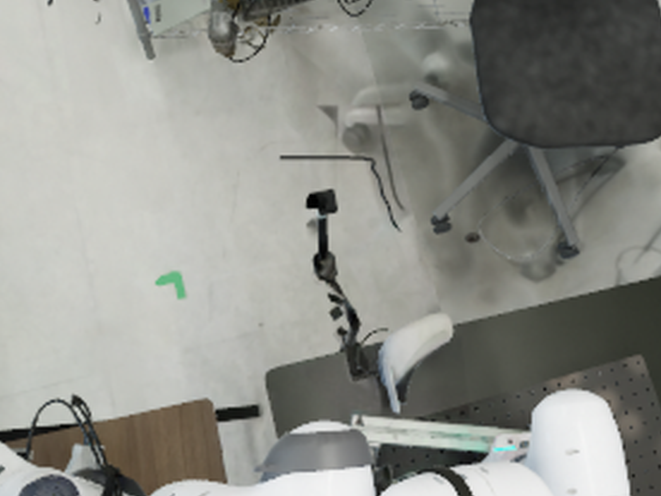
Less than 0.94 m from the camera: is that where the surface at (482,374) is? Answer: no
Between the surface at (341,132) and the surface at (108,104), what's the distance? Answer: 0.62 m
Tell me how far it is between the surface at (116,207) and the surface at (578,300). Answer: 1.29 m
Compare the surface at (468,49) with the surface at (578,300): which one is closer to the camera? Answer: the surface at (578,300)
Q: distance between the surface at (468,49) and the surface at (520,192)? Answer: 0.46 m
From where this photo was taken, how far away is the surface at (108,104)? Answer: 2.37 m
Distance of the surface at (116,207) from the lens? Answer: 2.30 m
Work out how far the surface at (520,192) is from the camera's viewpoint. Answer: 2.36 m
